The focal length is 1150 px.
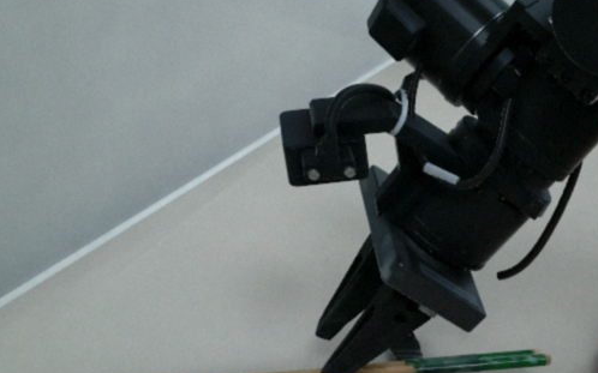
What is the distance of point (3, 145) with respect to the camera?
670 millimetres

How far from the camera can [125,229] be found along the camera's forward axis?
0.788m

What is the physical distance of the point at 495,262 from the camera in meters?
0.772

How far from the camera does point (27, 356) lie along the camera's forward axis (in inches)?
26.13

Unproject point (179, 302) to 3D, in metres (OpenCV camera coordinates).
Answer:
(-0.075, 0.073, 0.716)

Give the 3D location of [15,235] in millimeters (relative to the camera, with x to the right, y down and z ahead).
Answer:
(-175, 30, 703)

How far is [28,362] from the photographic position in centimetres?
65.9

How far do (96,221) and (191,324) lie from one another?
0.116 meters

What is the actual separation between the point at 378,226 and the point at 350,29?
16.51 inches

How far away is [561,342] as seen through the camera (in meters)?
0.699

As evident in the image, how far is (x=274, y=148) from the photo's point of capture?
90.0 centimetres

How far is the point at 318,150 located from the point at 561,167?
121 mm

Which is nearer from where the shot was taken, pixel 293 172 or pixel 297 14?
pixel 293 172

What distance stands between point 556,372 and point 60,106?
0.336m

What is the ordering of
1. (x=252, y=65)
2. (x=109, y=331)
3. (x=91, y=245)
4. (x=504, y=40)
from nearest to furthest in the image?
1. (x=504, y=40)
2. (x=109, y=331)
3. (x=91, y=245)
4. (x=252, y=65)

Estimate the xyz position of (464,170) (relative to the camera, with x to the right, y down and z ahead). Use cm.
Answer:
(8.1, -0.8, 56.5)

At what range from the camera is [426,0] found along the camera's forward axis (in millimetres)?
564

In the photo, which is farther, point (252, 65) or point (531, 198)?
point (252, 65)

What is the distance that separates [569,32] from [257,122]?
1.388 feet

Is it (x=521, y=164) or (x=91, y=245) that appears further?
(x=91, y=245)

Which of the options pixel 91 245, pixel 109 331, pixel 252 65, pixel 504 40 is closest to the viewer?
pixel 504 40

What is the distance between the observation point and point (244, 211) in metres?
0.815

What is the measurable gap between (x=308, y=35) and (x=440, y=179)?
0.387 meters
